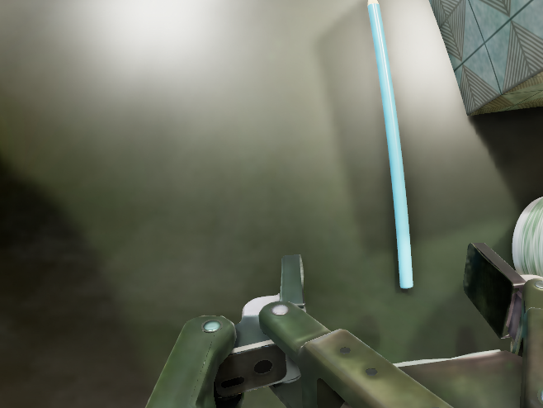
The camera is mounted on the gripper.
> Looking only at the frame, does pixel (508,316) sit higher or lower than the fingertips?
lower
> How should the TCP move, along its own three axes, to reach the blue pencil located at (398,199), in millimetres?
right by 21 mm, up by 11 mm, forward by 55 mm
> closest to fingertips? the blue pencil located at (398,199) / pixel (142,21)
the blue pencil located at (398,199)
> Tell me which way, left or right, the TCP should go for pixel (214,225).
left
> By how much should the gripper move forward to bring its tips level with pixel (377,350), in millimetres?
33 mm
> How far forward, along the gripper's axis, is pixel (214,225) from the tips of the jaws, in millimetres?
57 mm
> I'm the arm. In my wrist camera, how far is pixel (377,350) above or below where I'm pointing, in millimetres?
down by 67 mm
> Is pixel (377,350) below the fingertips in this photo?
yes
